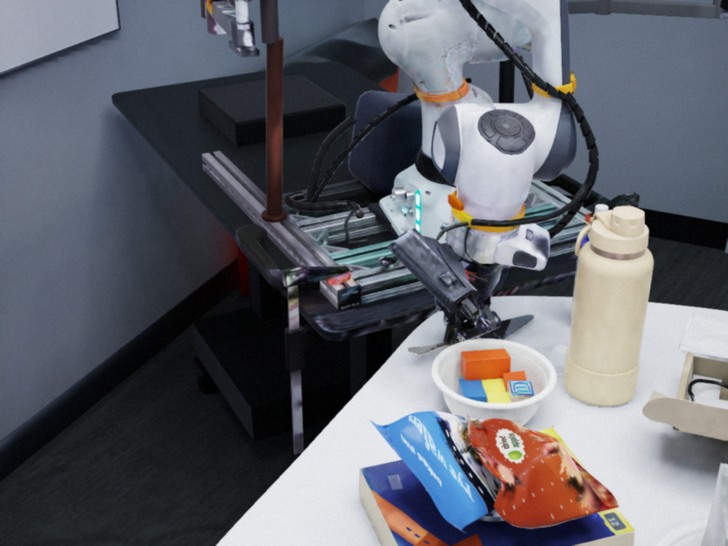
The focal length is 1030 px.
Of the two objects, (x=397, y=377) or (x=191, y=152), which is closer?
(x=397, y=377)

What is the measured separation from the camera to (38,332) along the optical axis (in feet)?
7.908

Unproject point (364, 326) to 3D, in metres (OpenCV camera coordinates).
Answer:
(0.001, 0.078, 1.501)

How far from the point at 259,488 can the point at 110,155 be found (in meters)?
0.883

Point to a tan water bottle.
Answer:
(602, 296)

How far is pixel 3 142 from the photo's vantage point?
2.186 m

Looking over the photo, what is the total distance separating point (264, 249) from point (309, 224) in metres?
0.086

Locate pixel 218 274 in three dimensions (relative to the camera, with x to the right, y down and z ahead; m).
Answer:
(-0.436, 0.003, 3.097)

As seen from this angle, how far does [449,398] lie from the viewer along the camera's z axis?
1.271 meters

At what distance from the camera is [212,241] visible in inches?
119.63

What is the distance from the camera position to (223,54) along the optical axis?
288.6 centimetres

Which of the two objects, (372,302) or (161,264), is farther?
(161,264)

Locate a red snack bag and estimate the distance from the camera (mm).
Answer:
(534, 480), 993 mm

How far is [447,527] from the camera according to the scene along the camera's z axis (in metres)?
1.057

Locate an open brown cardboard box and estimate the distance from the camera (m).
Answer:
[672,411], 1.134 m

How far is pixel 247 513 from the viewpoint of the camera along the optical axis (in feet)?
3.753

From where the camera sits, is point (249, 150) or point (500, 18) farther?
point (249, 150)

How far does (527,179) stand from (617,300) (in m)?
0.185

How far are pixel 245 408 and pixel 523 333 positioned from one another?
3.384 feet

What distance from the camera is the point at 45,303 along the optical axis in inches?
95.05
